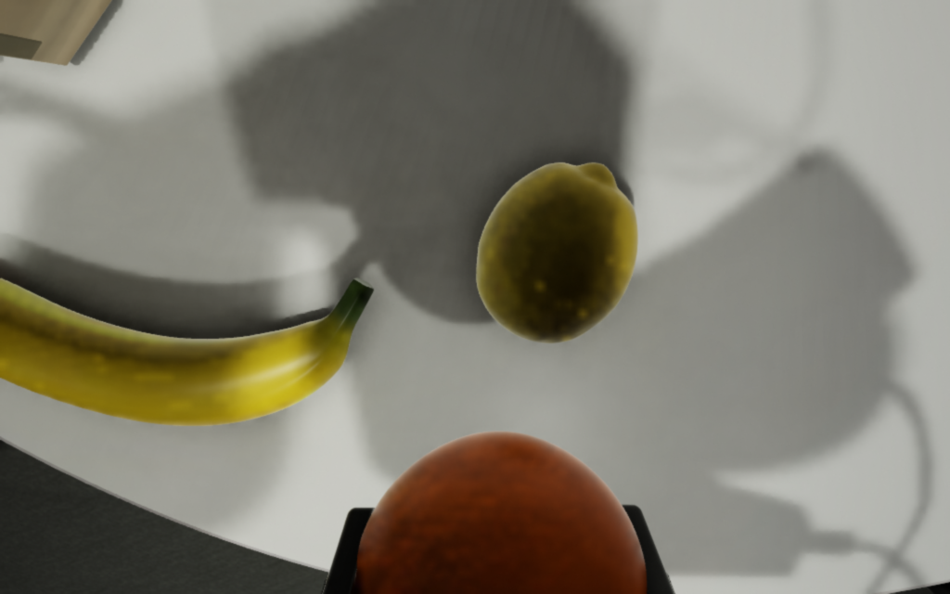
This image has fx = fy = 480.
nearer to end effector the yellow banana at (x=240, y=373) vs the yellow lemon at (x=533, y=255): The yellow lemon.
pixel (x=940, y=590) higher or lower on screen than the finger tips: Lower.
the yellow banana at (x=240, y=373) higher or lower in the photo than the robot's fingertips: Higher.
